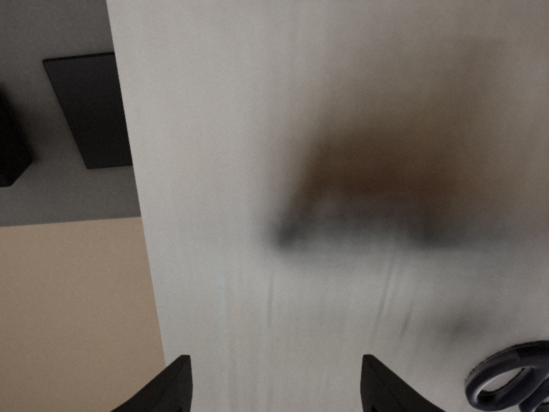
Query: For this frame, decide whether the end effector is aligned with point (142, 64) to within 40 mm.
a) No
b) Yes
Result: a)
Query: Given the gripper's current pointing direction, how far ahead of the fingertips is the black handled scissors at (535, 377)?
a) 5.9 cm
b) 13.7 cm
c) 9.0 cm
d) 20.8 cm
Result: a)
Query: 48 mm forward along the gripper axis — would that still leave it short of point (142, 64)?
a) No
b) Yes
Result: a)
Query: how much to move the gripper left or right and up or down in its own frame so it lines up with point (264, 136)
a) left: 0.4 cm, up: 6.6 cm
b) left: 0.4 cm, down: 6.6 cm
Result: a)
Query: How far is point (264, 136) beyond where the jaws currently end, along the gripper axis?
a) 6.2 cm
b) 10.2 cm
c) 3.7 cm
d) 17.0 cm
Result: c)
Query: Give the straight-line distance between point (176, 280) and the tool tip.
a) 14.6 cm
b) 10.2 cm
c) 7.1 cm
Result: c)
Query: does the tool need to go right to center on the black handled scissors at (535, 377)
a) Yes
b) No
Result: a)
